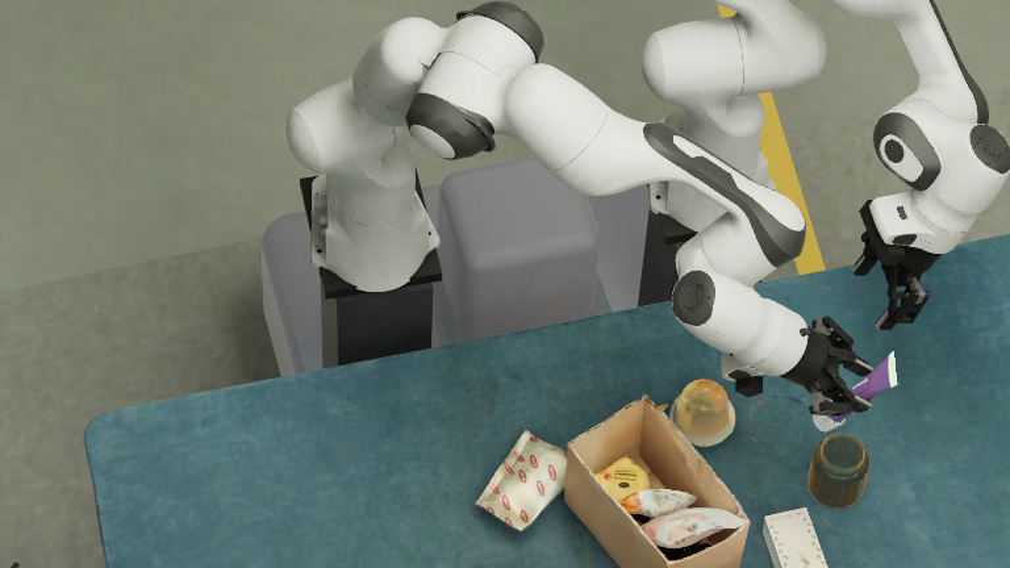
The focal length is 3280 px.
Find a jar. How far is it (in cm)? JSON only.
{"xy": [839, 488], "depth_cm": 446.6}
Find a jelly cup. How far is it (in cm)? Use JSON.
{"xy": [698, 420], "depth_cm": 452.3}
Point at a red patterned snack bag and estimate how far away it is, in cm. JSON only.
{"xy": [522, 472], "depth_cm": 449.5}
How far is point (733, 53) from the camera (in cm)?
446.1
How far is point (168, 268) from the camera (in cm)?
561.5
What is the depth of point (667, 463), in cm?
446.5
